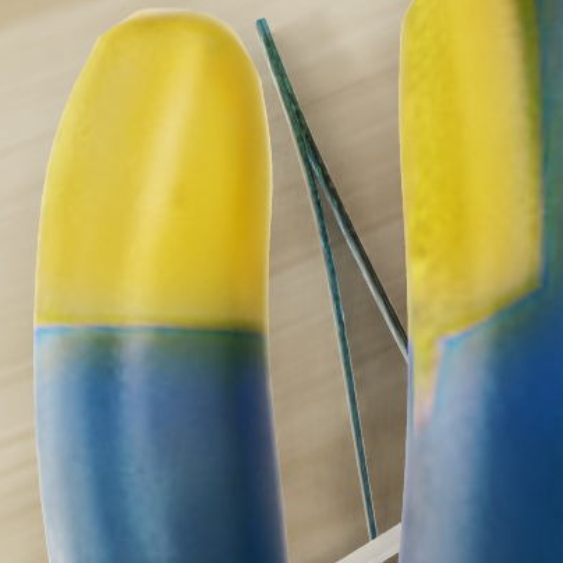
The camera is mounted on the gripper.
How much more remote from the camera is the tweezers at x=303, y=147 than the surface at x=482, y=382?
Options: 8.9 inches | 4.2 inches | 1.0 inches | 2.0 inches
2.0 inches
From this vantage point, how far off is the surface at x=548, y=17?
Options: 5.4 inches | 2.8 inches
2.8 inches
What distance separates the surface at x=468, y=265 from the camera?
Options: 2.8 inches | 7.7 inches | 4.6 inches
2.8 inches
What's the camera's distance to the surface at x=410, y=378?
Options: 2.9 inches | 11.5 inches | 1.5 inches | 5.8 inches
2.9 inches
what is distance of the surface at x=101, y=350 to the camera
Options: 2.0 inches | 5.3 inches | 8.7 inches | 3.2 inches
3.2 inches
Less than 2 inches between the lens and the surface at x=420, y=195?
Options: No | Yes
No
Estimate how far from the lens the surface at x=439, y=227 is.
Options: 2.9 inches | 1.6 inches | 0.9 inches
2.9 inches
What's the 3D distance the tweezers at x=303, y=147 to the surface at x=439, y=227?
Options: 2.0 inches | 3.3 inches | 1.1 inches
2.0 inches
